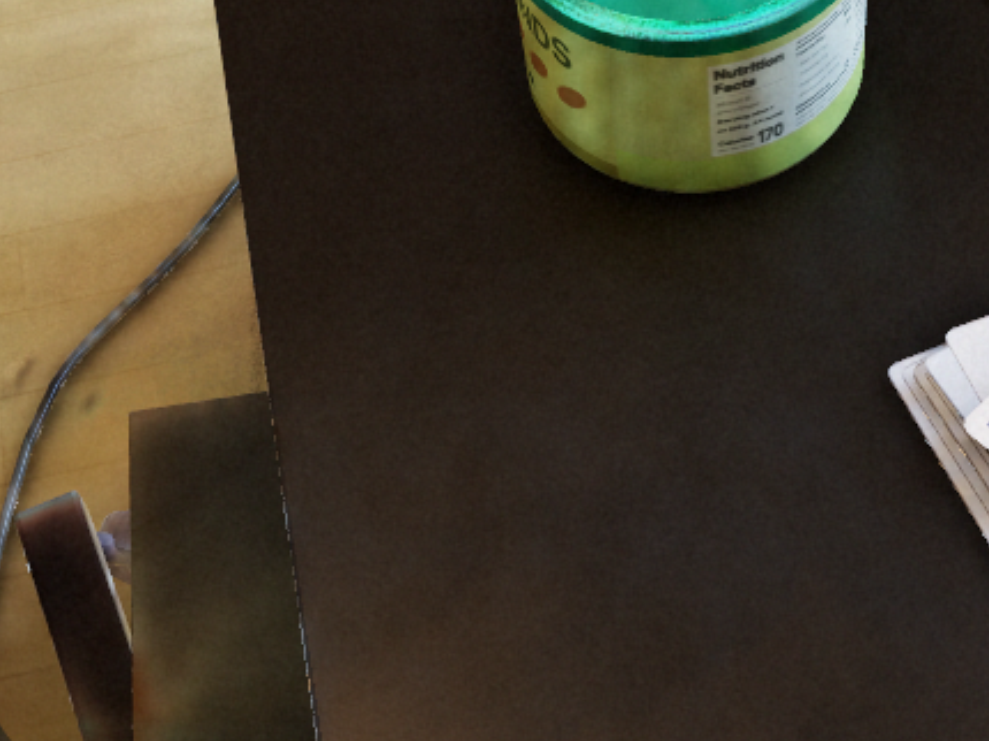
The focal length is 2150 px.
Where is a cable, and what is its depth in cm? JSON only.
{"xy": [175, 256], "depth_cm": 142.8}
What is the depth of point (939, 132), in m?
0.524
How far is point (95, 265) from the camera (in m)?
1.441
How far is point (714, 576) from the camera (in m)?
0.459
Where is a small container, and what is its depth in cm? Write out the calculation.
Pixel: (661, 109)
Endpoints: (531, 89), (862, 71)
Apparent span = sqrt((862 - 531)^2 + (89 - 71)^2) = 331 px
Real span: about 8.0 cm
Depth = focal length * real span / apparent span = 2150 * 8.0 / 331 = 52.0 cm
